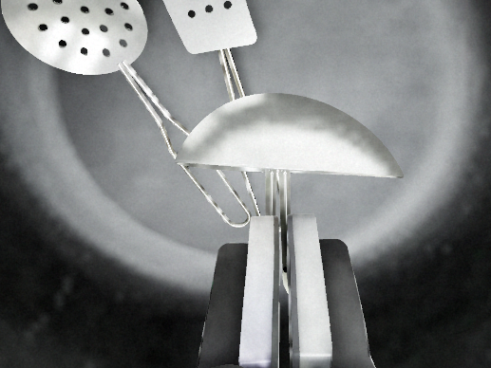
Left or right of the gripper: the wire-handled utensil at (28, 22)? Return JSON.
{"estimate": "left"}

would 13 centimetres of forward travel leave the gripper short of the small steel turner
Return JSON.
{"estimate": false}

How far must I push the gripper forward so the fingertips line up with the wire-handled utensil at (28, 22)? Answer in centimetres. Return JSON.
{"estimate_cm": 9.3}

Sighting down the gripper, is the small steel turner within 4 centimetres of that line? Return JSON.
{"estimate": true}

